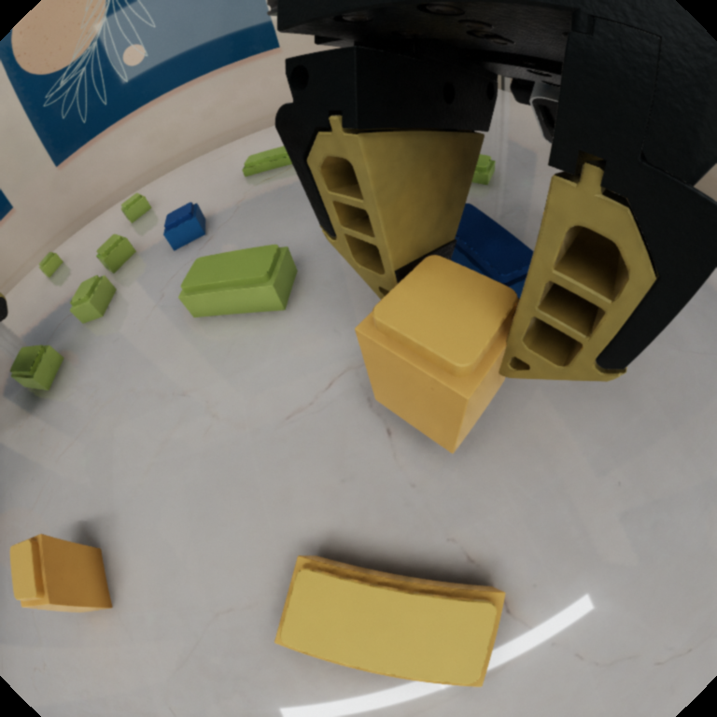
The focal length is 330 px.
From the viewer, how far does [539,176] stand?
0.22 m

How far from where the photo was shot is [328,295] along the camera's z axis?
174mm

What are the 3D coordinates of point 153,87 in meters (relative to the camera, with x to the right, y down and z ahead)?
(-0.313, -0.414, 0.311)

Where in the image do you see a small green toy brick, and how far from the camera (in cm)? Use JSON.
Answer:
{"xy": [112, 251], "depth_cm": 24.0}

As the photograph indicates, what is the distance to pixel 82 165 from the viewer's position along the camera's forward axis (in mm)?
345

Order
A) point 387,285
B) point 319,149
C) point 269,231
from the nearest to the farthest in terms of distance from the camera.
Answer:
point 319,149 → point 387,285 → point 269,231

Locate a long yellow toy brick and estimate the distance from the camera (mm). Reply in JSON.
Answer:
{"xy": [459, 646], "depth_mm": 62}

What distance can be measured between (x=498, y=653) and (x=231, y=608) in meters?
0.10

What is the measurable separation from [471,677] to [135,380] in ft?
0.70

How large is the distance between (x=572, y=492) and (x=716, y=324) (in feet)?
0.53

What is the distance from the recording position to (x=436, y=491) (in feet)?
0.36

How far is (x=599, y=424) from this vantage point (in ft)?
0.36

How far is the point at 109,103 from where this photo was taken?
29.4cm

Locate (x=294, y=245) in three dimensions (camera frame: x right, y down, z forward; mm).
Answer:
(-42, -75, 207)

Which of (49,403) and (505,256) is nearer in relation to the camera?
(505,256)

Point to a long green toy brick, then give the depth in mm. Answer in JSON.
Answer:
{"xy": [210, 276], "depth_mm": 166}

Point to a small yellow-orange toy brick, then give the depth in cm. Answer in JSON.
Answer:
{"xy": [444, 340], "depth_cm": 6.7}

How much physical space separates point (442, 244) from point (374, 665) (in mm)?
122

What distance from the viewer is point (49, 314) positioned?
0.25 m

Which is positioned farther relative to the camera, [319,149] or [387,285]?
[387,285]

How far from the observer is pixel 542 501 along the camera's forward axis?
0.10 meters

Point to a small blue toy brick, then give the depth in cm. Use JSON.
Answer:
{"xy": [189, 223], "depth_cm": 22.9}
